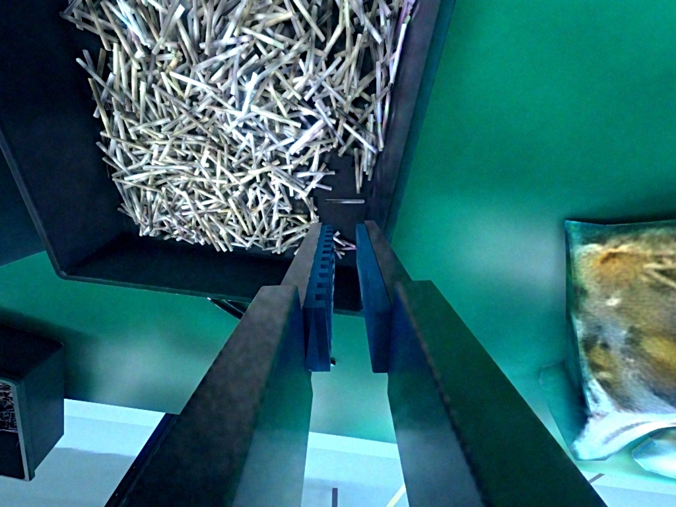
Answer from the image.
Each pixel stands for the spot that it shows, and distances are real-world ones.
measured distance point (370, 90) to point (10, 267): 0.285 meters
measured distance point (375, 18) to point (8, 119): 0.167 meters
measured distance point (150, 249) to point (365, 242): 0.162 meters
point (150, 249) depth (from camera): 0.156 meters
